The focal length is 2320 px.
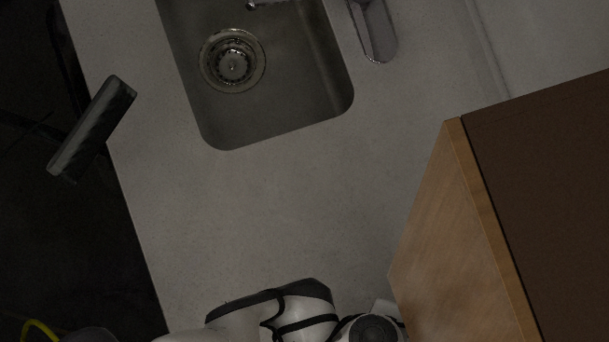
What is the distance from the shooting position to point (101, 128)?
3.384m

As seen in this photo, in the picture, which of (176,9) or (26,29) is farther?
(26,29)

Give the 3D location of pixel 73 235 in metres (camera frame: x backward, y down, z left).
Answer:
(-4.629, 0.128, 0.462)

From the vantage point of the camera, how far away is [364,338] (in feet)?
10.758

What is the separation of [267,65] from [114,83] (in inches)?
25.03

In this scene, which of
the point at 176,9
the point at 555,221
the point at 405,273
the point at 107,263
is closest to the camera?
the point at 555,221

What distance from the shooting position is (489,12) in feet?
12.116

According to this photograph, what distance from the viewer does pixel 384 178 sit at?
3.793 m

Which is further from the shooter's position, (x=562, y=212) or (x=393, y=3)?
(x=393, y=3)

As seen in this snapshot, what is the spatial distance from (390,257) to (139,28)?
1.854 feet

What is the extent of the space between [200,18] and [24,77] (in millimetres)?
809

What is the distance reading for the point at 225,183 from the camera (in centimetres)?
377.8

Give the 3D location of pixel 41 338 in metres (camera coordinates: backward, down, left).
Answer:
(-4.571, 0.331, 0.519)

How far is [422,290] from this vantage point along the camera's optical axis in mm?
2986

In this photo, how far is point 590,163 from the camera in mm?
2503

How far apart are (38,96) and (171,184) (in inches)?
39.27

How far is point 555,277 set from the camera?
8.095 ft
